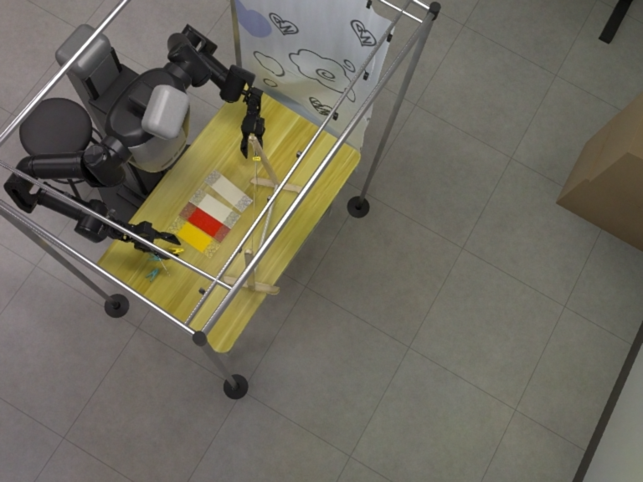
Q1. what's the real distance the wooden drying stand near 275,184 to the red rectangular strip near 208,226
Don't use digits.
A1. thirty-two centimetres

Q2. Judging by depth only, is the spot at 578,228 nearer to the viewer than the red rectangular strip near 208,226? Answer yes or no.
A2. no

Q3. Report the depth value at the yellow rectangular strip near 189,233. Don't use digits.
A3. two hundred seventy centimetres

Q4. How far away from the viewer does the wooden drying stand near 275,184 sit? Don't use digits.
A4. two hundred seventy-six centimetres

Q5. nearer the camera? the spot at 2,277 or the spot at 148,123
A5. the spot at 148,123

Q6. between the spot at 137,229 and the spot at 477,21 which is further from camera
A6. the spot at 477,21

Q7. Please report the distance between the lens and the spot at 92,155. Don't use digits.
A7. two hundred thirteen centimetres

